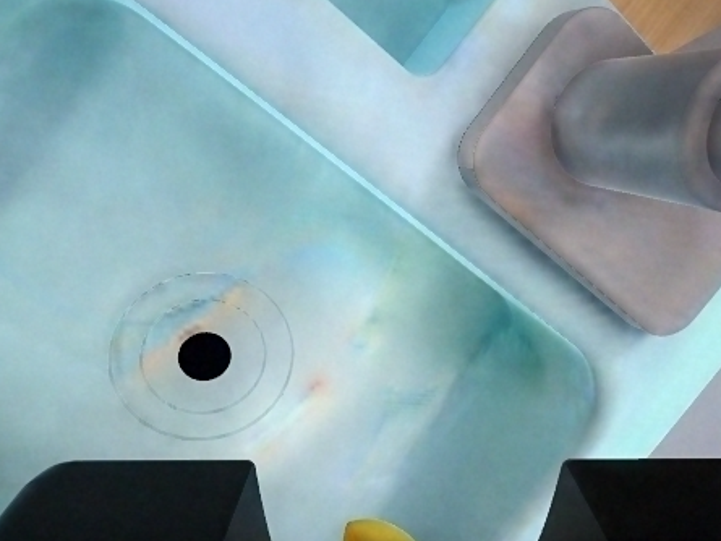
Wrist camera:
Query: Next: the spot at pixel (655, 146) or the spot at pixel (462, 441), which is closer to the camera? Tell me briefly.
Result: The spot at pixel (655, 146), it seems.
Query: At what distance from the camera does the spot at pixel (661, 298) appear? Answer in a sentence.
Result: It's 0.143 meters away.
Query: what's the real distance the spot at pixel (410, 33) to the spot at pixel (559, 297)
Answer in a sentence.
Result: They're about 0.086 meters apart.
Query: Along the viewing direction, how far away is the spot at pixel (75, 162)? Answer in a sentence.
Result: The spot at pixel (75, 162) sits about 0.165 meters away.
Query: Estimate, in the real 3D scene, the distance from the spot at pixel (75, 162) to the spot at pixel (661, 298). Tell me briefly.
Result: Close to 0.174 meters.
Query: Find the distance between the spot at pixel (462, 441) and the spot at pixel (655, 146). Answer in a sentence.
Result: My estimate is 0.141 meters.
